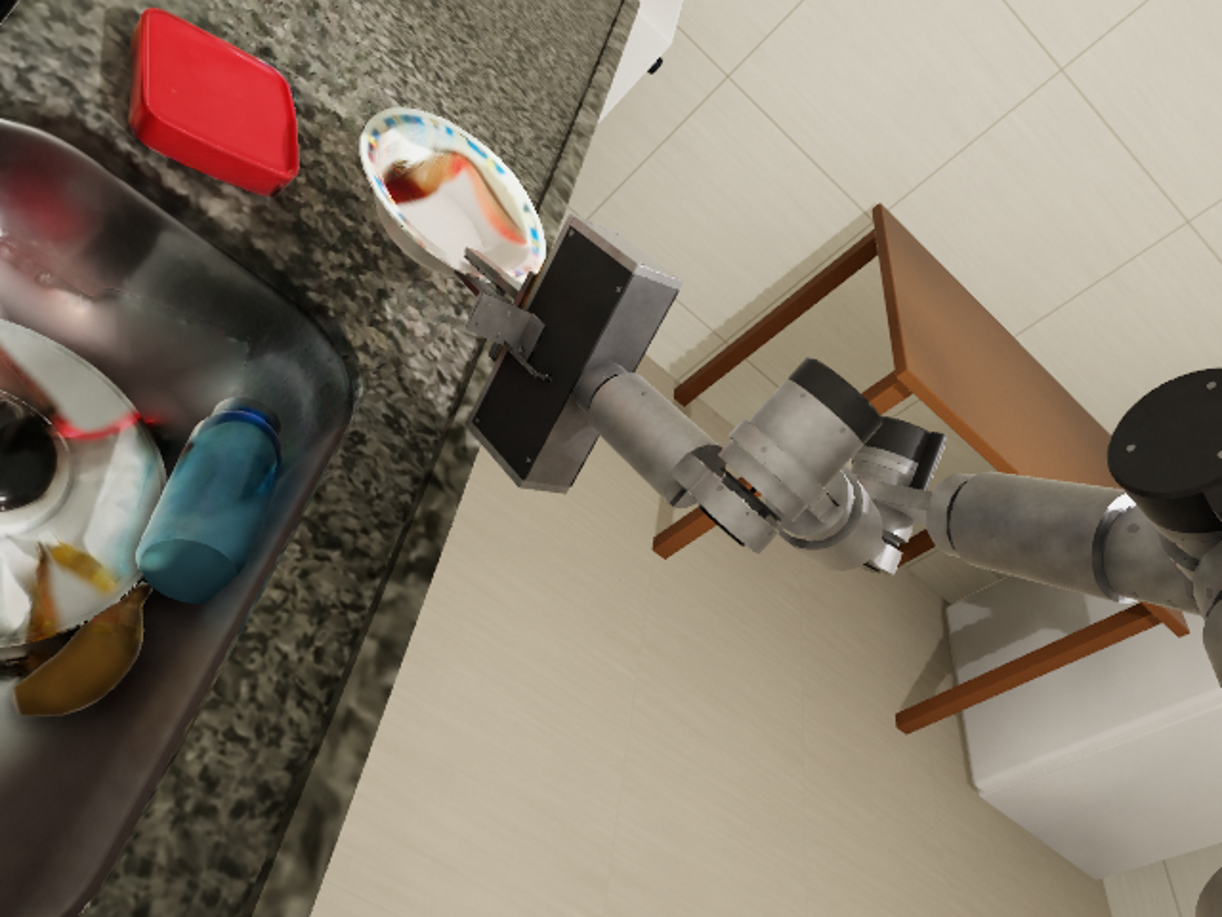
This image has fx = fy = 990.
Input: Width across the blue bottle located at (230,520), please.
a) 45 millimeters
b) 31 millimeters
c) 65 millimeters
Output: c) 65 millimeters
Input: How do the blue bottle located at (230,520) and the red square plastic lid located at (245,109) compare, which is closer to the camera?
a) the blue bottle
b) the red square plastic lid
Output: a) the blue bottle
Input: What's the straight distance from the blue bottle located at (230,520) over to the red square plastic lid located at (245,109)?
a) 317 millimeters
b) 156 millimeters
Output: a) 317 millimeters
